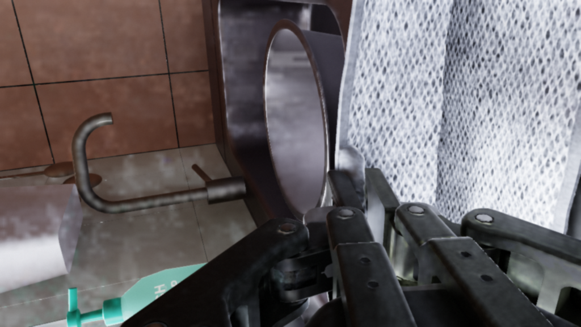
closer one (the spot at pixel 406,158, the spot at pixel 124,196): the spot at pixel 406,158
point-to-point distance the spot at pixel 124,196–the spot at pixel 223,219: 23.5cm
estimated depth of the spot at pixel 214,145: 110.7cm
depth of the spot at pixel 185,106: 105.9cm
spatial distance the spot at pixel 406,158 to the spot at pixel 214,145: 96.3cm
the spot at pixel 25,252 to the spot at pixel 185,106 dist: 57.0cm
